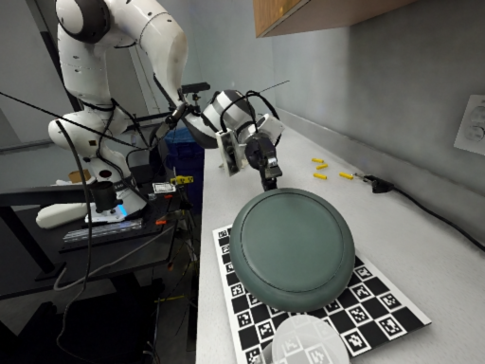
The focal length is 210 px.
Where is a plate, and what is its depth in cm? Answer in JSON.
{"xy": [300, 257], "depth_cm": 38.5}
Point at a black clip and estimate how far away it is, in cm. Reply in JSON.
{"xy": [375, 182], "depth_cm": 70.0}
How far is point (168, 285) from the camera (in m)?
1.504
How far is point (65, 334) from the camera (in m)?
1.094
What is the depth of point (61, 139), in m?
0.624
